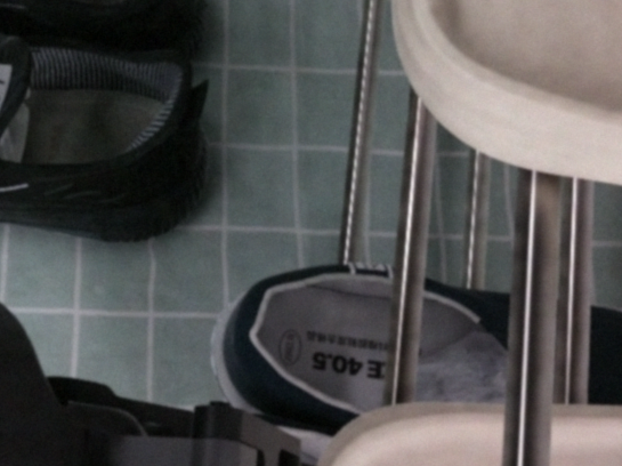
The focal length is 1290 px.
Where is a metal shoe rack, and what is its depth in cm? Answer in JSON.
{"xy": [530, 252], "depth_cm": 33.0}
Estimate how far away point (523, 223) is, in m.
0.34
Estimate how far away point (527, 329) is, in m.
0.32
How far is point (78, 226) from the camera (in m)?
0.68
